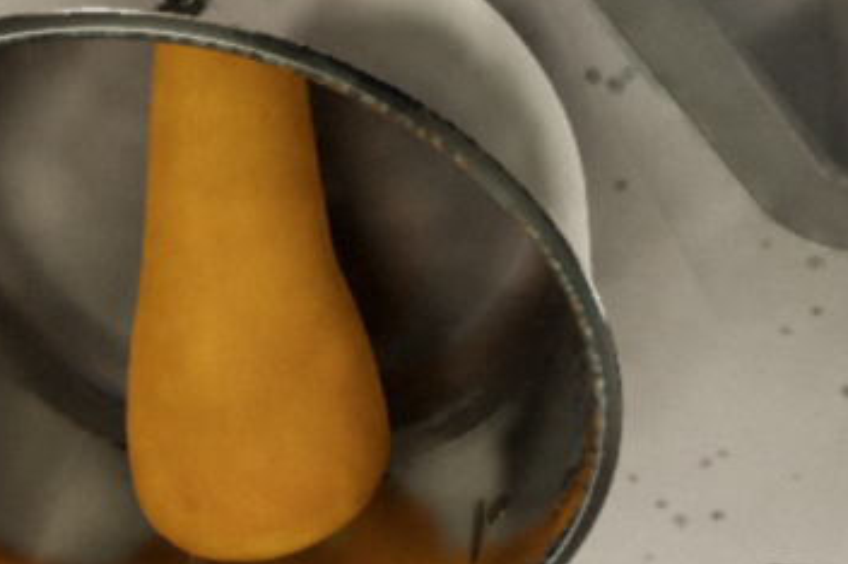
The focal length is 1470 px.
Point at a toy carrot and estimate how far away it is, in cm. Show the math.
Position in the image: (254, 459)
Edge pixels: (137, 301), (354, 301)
Span in pixels = 354 - 137 = 217 px
Real span ~ 3.5 cm
Distance from the camera = focal length * real span / span in pixels = 1470 * 3.5 / 217 = 23.7 cm
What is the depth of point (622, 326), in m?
0.282
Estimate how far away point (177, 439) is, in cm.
24.0
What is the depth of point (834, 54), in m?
0.284
